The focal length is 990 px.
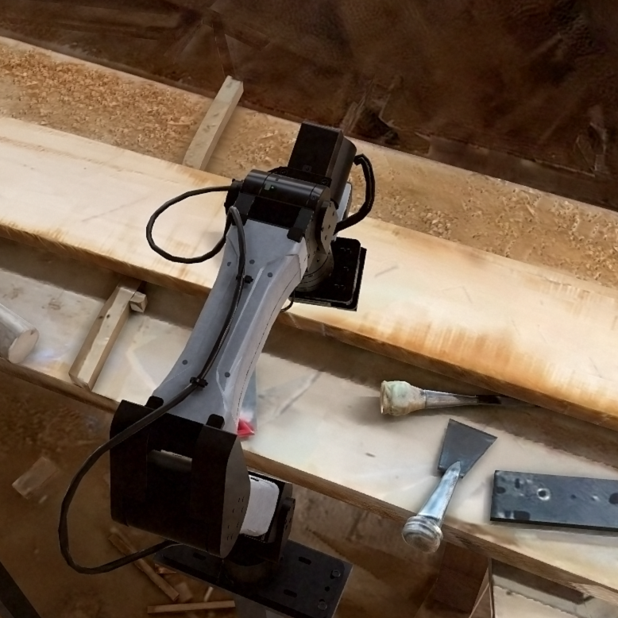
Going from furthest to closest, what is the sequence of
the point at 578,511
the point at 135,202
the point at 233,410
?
the point at 135,202, the point at 578,511, the point at 233,410

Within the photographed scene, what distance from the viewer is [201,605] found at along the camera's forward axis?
2.04 metres

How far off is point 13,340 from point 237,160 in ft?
1.49

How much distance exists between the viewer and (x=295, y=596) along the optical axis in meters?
1.08

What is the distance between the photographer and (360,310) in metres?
1.29

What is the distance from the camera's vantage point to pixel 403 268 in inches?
52.47

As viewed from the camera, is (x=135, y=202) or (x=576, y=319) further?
(x=135, y=202)

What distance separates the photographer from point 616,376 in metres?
1.23

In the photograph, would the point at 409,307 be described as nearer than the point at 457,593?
Yes

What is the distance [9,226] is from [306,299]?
595 mm

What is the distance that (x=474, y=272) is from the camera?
132.7 centimetres

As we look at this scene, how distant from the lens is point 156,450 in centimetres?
77.0

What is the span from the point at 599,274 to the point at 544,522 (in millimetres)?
395

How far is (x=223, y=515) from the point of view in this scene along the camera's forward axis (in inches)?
28.16

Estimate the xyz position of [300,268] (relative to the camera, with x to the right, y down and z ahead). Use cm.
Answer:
(-0.7, -3.2, 79.8)

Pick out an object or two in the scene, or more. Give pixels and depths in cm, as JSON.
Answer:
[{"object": "chisel", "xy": [403, 402], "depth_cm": 123.6}, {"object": "wooden batten", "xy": [84, 374], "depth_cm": 127.7}]

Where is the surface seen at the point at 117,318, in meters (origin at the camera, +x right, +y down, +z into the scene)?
(-0.258, 0.013, 1.326)

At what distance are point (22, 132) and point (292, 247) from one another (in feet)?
2.83
